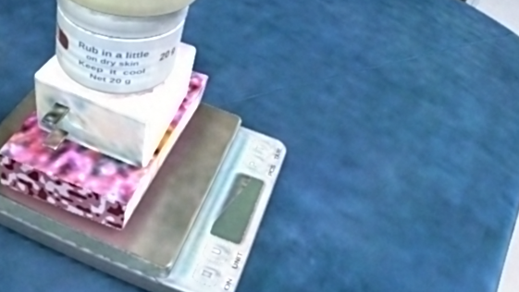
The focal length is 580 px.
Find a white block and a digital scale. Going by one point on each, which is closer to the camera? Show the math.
White block: pixel (129, 126), depth ≈ 21.0 cm
Digital scale: pixel (203, 196), depth ≈ 24.7 cm
Comparison: 21.0 < 24.7
Answer: white block
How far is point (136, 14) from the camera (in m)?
0.184
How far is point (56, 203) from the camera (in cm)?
22.2
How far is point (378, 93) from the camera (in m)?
0.372
